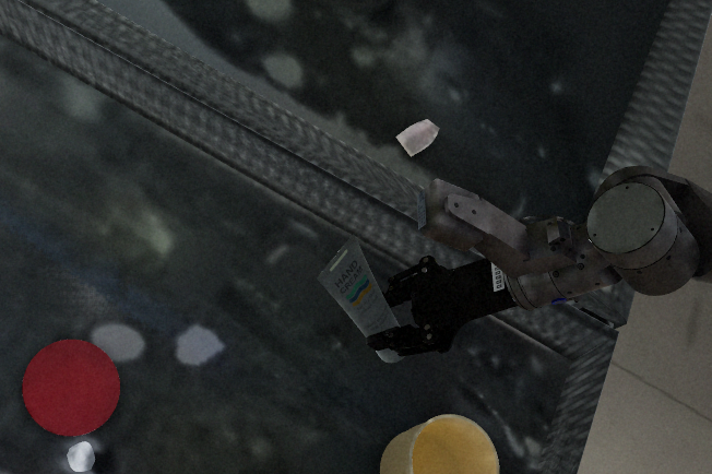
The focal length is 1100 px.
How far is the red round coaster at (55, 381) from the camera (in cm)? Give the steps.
True span ~ 8.9 cm
Edges: (36, 422), (105, 352)
Span in the image = sqrt((105 - 36)**2 + (422 - 352)**2) = 98 px
Depth = focal length * true span / span in the image = 1100 * 8.9 / 98 = 99.9 cm
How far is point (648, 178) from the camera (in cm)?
91.7
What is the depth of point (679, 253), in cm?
88.5
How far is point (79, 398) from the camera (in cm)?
101.2
